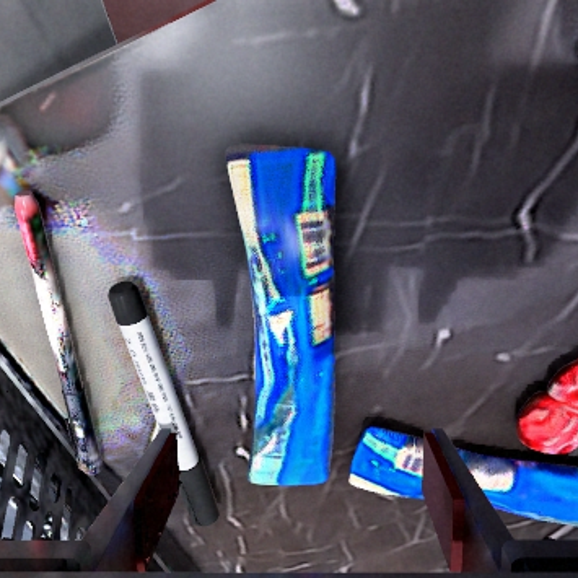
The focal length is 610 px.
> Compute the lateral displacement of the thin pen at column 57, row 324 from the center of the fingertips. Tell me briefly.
Looks like 106mm to the left.
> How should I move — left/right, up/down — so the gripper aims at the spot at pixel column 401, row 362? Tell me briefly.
I'd say 46mm to the right and 6mm up.
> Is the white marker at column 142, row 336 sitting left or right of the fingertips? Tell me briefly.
It's left for the white marker at column 142, row 336.
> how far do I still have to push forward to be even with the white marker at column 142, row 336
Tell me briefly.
About 66mm.
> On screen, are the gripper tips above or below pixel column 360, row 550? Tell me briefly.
The gripper tips appear above pixel column 360, row 550 in the picture.
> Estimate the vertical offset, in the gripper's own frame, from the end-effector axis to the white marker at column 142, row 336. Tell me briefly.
It's 25mm up in the gripper's frame.
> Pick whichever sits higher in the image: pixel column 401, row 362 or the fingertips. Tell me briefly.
Pixel column 401, row 362 is higher in the image.
